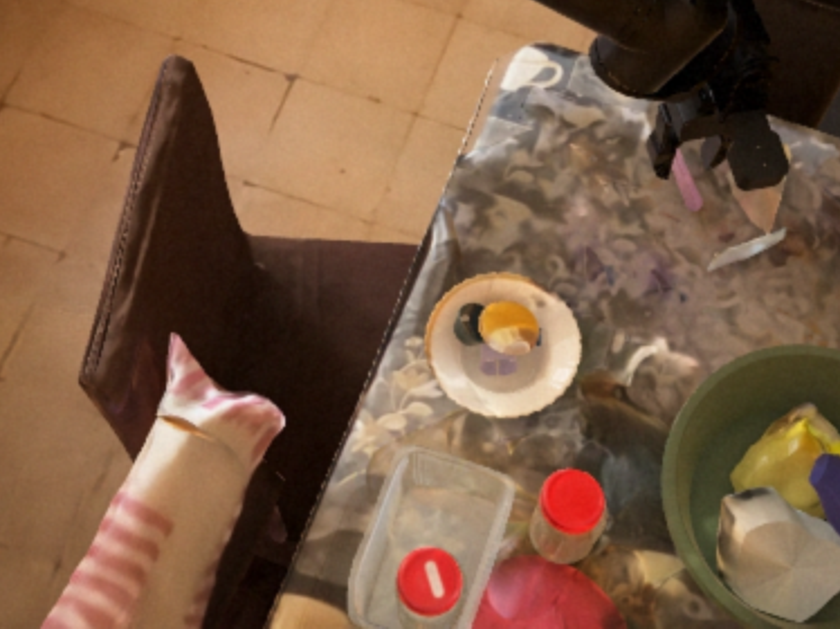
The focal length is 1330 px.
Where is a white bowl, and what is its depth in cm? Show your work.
Pixel: (562, 351)
Endpoints: (426, 329), (579, 360)
Apparent size = √((579 − 426)² + (360 − 329)²) = 156 px
Physical size ≈ 15.6 cm
Distance from the camera = focal length × physical size ÷ apparent size = 1330 × 15.6 ÷ 156 = 133.0 cm
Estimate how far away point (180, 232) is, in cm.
139.4
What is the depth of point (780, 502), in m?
1.239
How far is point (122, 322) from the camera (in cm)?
124.4
